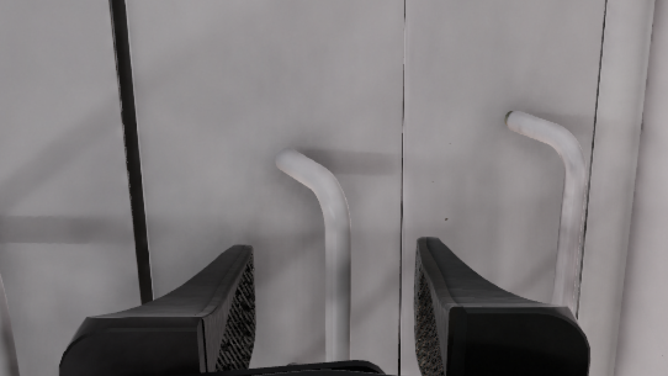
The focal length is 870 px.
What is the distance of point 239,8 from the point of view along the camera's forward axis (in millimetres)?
206

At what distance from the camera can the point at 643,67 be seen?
28.5 cm

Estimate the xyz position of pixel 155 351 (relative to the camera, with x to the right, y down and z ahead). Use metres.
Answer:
(-0.030, 0.028, 0.149)

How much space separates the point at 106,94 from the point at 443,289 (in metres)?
0.086

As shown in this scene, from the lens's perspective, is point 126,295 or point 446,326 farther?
point 126,295

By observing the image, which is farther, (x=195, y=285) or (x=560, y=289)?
(x=560, y=289)

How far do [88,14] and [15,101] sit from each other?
2.4 centimetres

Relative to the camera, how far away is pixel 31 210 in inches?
7.67

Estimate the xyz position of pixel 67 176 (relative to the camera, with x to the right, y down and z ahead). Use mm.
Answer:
(-60, -2, 197)

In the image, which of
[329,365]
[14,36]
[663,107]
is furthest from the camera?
[663,107]

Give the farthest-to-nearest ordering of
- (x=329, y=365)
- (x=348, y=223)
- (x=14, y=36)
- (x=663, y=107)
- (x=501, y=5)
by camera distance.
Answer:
(x=663, y=107) > (x=501, y=5) > (x=348, y=223) > (x=14, y=36) > (x=329, y=365)

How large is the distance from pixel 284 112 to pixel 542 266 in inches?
4.57

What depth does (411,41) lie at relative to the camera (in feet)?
0.768

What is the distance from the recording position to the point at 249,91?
214 mm

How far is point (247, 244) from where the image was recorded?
227 millimetres

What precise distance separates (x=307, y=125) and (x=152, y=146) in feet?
0.136

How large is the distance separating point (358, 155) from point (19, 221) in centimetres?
8.8

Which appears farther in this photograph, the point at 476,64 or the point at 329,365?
the point at 476,64

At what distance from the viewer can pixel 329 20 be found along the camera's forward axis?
21.9 centimetres

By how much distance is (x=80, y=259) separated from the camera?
0.204m

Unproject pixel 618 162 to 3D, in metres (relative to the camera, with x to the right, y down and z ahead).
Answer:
(0.096, -0.009, 0.292)

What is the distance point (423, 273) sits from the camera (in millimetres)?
196
